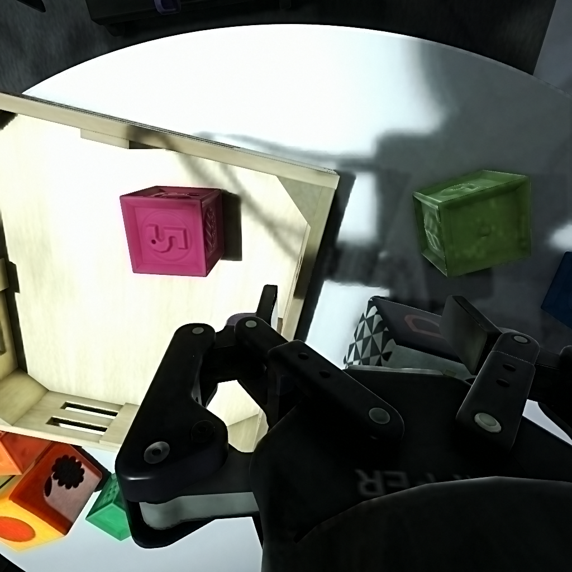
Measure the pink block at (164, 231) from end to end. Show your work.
True size ≈ 7.4 cm
Edges: (125, 231), (223, 231)
Size in the image = 223 - 125 = 98 px
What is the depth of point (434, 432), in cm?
7.7
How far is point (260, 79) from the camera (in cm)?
21.6
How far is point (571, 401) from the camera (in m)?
0.109
